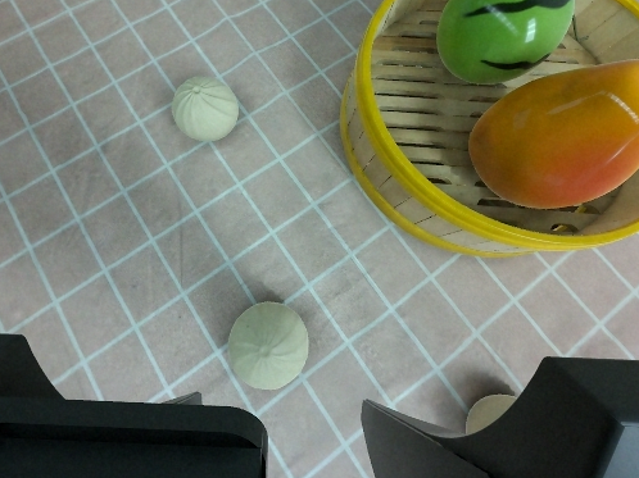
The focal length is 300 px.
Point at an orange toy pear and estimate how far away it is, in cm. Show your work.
Pixel: (597, 151)
Endpoints: (591, 66), (620, 184)
Span in the image = sqrt((620 - 591)^2 + (184 - 66)^2) = 122 px
Actual span: about 6.4 cm
Distance = focal length * actual span / span in the image = 300 * 6.4 / 122 = 15.7 cm
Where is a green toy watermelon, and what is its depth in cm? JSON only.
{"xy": [502, 5], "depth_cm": 17.4}
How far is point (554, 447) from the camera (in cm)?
4.4
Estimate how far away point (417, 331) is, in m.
0.211
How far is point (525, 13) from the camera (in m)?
0.171
